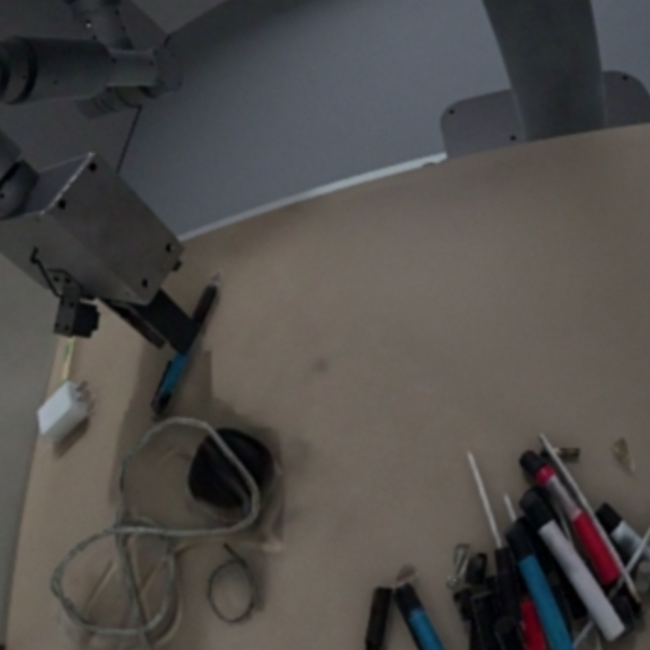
Depth reading at the white pen barrel near 536,508? I need it in cm. Reply in plain English.
About 21.3cm from the camera.
Is point 77,55 in front of point 499,124, as seen from the camera?
yep
Depth-wise, which is further back, point 208,456 or point 159,226? Reply in plain English.
Point 208,456 is more distant.
What's the range from the camera to the small black cylinder near 374,621? I need it in cm. Reply in plain English.
That's 22.9cm.
Does the red pen barrel near 533,460 lie beyond 16cm of the camera?
yep
So how far away from us is point 600,538 in this picture? I need it in cm. Reply in plain English.
The camera is 19.6cm from point 600,538.
Which is the more faraway one, point 458,148 or point 70,0? Reply in plain English.
Farther: point 458,148
